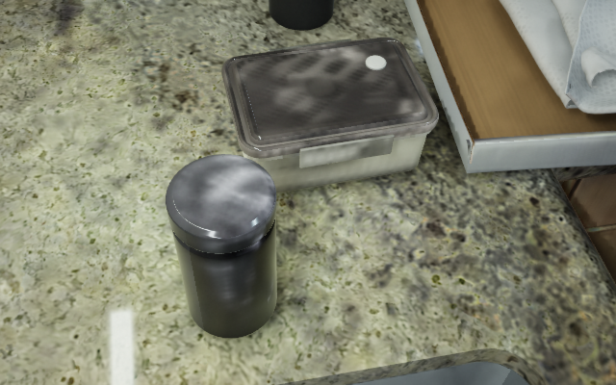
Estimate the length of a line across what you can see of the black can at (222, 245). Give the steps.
Actual size ≈ 6.3 cm
Edges: (175, 246), (276, 245)
Size in the image = √((276 − 175)² + (246 − 245)²) = 101 px
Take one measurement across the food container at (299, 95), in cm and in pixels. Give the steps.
Actual size ≈ 16.5 cm
Edges: (234, 127), (430, 95)
Size in the image = √((430 − 234)² + (127 − 95)²) = 199 px
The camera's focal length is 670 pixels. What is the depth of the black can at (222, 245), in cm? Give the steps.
Distance = focal length × actual size / size in the image = 670 × 6.3 / 101 = 41.8 cm
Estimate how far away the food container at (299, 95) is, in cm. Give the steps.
Distance = focal length × actual size / size in the image = 670 × 16.5 / 199 = 55.6 cm
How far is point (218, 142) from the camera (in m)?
0.608
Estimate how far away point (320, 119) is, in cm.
53.2
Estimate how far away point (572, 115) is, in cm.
63.9
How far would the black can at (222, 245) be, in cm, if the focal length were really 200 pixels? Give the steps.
Distance = focal length × actual size / size in the image = 200 × 6.3 / 101 = 12.5 cm
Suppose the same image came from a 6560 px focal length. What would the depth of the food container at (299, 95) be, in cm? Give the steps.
Distance = focal length × actual size / size in the image = 6560 × 16.5 / 199 = 543.9 cm
